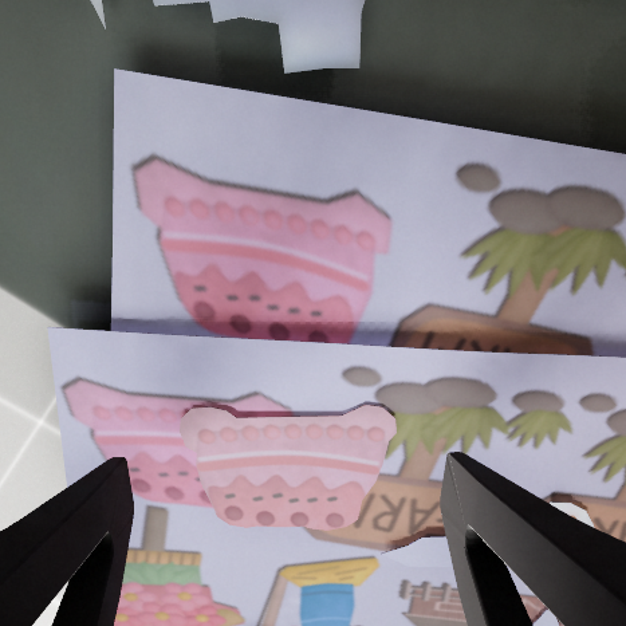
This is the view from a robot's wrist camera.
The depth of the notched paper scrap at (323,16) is 9cm.
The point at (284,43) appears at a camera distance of 9cm.
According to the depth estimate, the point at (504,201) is 11cm from the camera.
